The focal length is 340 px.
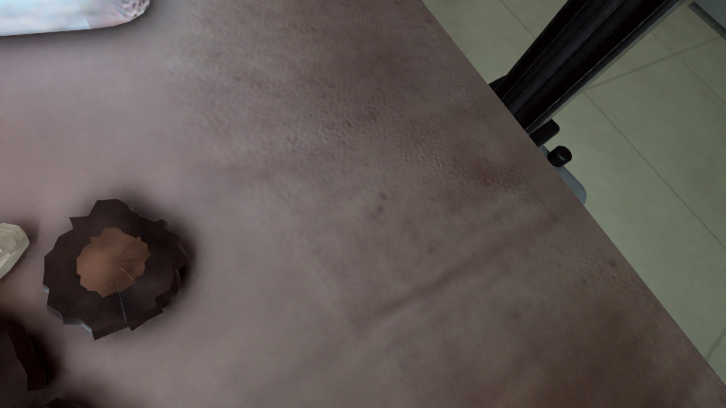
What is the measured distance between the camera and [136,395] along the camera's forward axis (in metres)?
0.065

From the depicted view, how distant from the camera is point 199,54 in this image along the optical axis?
10.5 cm

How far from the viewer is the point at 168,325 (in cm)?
7.1

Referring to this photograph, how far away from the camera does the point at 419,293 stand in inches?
3.52

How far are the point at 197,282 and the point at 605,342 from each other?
11.2cm

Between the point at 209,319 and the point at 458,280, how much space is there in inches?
2.51

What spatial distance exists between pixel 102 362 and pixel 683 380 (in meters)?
0.151

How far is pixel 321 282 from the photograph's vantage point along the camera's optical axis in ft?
0.275

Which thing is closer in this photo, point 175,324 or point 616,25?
point 175,324

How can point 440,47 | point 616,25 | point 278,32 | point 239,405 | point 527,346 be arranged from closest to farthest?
point 239,405 → point 527,346 → point 278,32 → point 440,47 → point 616,25

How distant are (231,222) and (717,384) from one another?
0.150 meters

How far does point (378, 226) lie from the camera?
95 millimetres

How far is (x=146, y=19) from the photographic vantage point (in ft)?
0.344

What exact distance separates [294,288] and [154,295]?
0.029 m

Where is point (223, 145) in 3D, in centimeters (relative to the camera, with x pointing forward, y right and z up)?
(9.3, -3.8, 1.6)

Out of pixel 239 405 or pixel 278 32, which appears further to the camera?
pixel 278 32

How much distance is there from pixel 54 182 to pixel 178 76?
42 millimetres

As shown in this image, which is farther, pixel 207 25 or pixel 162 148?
pixel 207 25

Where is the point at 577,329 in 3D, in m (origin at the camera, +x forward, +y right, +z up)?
(0.098, 0.062, -0.036)

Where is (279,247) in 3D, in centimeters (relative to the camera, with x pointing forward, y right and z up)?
(8.5, -2.1, -1.1)

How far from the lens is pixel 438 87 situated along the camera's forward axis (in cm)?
12.8

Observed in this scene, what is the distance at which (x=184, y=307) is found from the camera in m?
0.074

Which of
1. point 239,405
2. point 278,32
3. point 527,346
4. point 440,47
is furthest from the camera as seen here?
point 440,47
